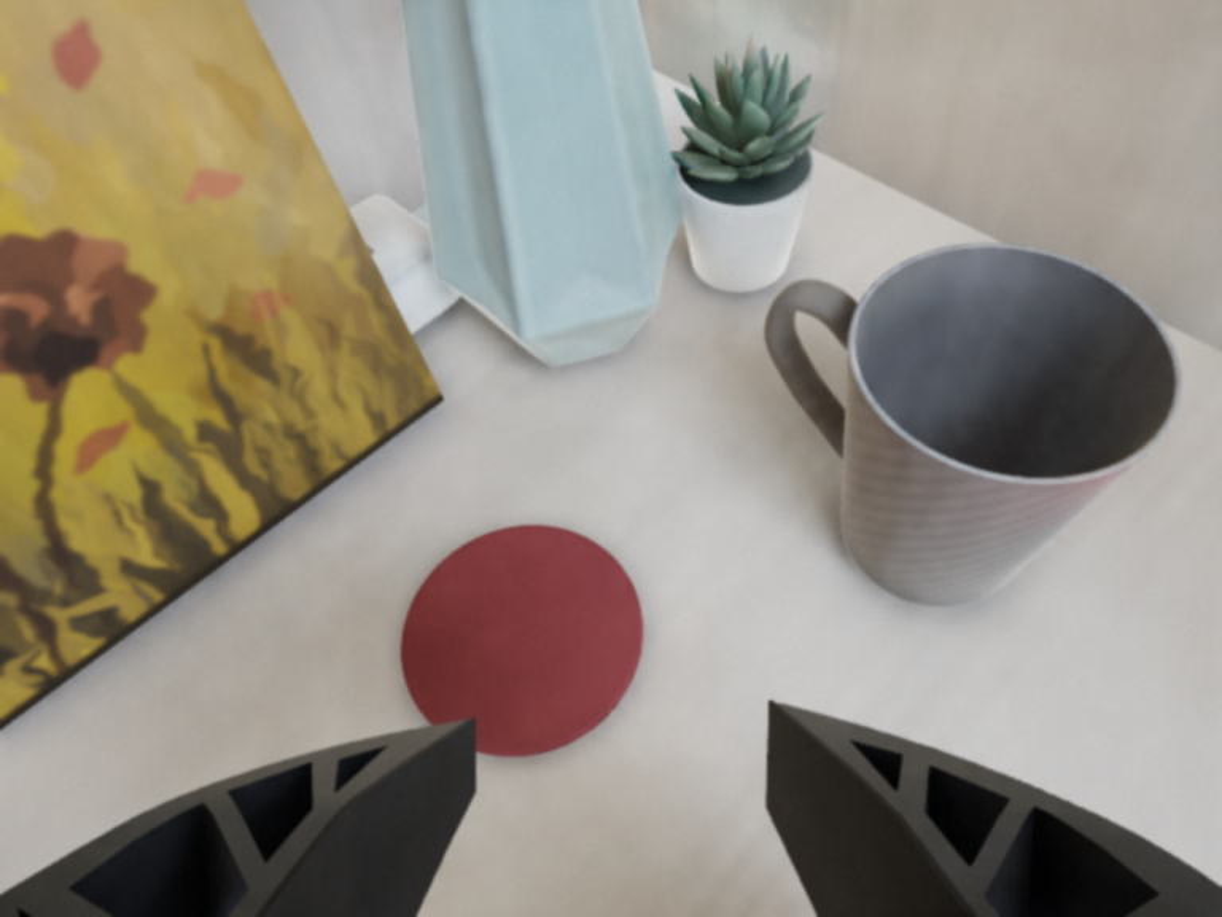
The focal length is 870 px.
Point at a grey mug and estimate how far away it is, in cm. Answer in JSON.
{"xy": [945, 360], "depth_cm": 30.1}
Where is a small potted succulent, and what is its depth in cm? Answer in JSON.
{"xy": [734, 161], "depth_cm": 34.7}
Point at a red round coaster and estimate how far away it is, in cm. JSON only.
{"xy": [525, 661], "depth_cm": 31.0}
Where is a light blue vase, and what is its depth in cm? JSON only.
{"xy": [579, 202], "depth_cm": 30.9}
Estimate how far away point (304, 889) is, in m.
0.072
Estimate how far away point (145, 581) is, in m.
0.325
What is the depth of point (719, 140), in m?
0.366
